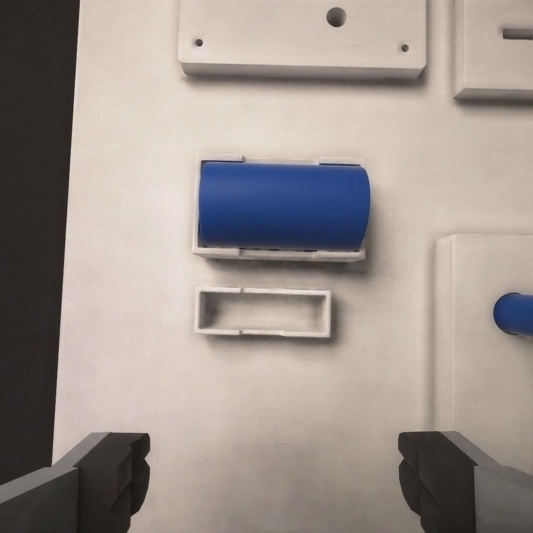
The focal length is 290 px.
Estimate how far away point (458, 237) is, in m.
0.12
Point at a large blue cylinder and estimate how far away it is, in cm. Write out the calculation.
Pixel: (278, 202)
Edge pixels: (198, 204), (369, 209)
Span in pixels = √((369 - 198)² + (209 - 204)²) = 171 px
Real span ≈ 5.8 cm
Distance = focal length · real span / span in pixels = 290 · 5.8 / 171 = 9.8 cm
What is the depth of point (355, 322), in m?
0.13
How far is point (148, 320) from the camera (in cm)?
12.8
